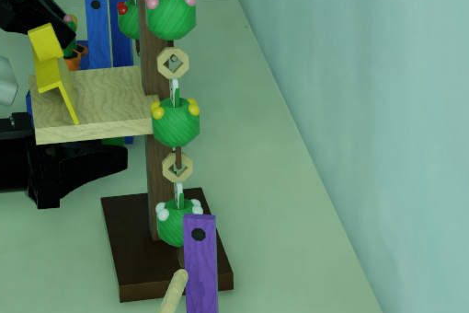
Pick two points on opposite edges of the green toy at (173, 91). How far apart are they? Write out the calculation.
True size: about 9.9 cm
Opposite edges: (172, 47), (177, 169)
Size in the image = sqrt((177 - 172)^2 + (169 - 47)^2) = 122 px
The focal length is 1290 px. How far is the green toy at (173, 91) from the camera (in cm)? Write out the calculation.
Depth = focal length * true size / size in the image = 1290 * 9.9 / 122 = 104.7 cm
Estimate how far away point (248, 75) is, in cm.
159.1
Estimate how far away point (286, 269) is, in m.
1.17
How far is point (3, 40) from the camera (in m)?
1.71
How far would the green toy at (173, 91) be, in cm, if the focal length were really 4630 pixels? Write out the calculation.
Depth = focal length * true size / size in the image = 4630 * 9.9 / 122 = 375.7 cm
